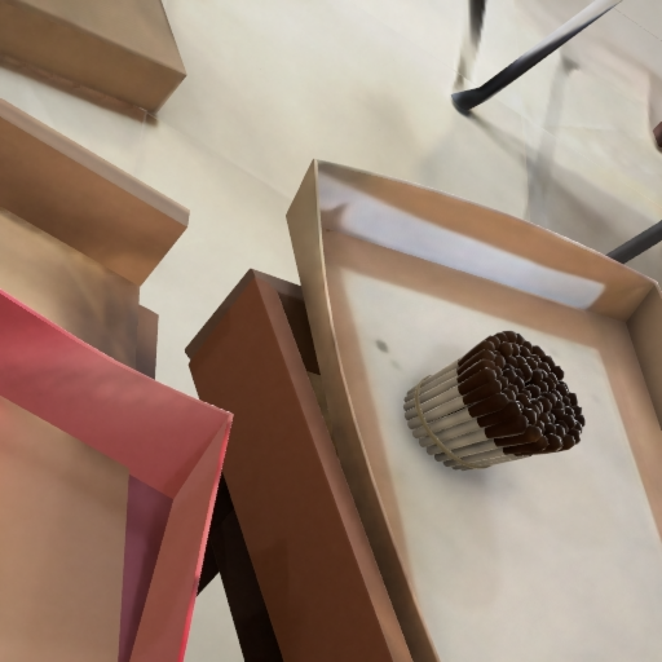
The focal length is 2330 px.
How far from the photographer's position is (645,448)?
48.66 inches

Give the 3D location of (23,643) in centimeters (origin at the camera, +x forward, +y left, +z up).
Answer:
(86.6, 11.4, -11.6)

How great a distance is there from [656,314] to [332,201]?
22.0cm

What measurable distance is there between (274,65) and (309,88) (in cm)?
5.8

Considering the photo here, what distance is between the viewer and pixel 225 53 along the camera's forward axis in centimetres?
306.2

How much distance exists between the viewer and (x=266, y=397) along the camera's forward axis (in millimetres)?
1081

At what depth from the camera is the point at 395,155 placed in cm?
316.4

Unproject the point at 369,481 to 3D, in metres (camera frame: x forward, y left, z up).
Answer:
(1.028, -0.017, -0.067)

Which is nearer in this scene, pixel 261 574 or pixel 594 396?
pixel 261 574

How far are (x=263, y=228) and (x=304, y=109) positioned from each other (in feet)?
1.106

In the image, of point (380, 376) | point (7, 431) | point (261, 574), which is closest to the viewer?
point (7, 431)

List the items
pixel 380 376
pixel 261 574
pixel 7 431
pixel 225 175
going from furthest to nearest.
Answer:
pixel 225 175 → pixel 380 376 → pixel 261 574 → pixel 7 431

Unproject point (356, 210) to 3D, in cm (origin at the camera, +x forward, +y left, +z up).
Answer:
(116.9, -1.3, 6.1)

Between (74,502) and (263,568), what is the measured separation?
0.137m

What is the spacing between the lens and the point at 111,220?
3.466ft

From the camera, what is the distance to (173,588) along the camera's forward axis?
0.901m

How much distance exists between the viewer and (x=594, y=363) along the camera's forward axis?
4.103 feet

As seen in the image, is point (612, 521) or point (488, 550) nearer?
point (488, 550)

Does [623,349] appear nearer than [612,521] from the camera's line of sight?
No

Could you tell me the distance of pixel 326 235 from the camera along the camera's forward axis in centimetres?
116.4

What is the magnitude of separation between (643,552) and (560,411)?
0.119 metres

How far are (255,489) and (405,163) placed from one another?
212.3cm

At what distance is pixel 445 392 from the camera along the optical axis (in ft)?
3.618
